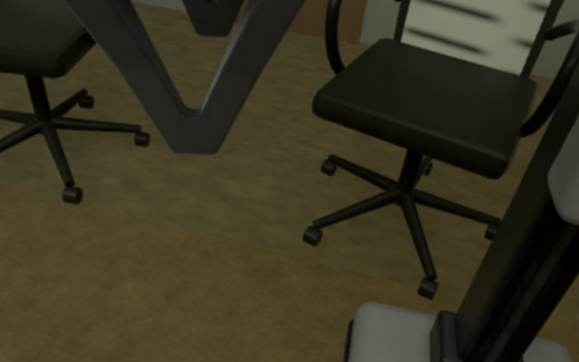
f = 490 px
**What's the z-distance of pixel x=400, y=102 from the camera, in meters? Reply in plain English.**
Pixel x=400, y=102 is at a depth of 1.21 m.

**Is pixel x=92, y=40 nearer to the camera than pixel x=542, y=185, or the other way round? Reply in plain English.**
Of the two, pixel x=542, y=185 and pixel x=92, y=40, the one nearest the camera is pixel x=542, y=185.

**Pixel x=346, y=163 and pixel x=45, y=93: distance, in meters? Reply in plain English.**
The estimated distance from pixel x=45, y=93 to pixel x=346, y=163 is 1.02 m.

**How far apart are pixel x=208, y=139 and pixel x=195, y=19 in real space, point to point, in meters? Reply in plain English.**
Going straight from pixel x=208, y=139 to pixel x=195, y=19 covers 0.09 m.

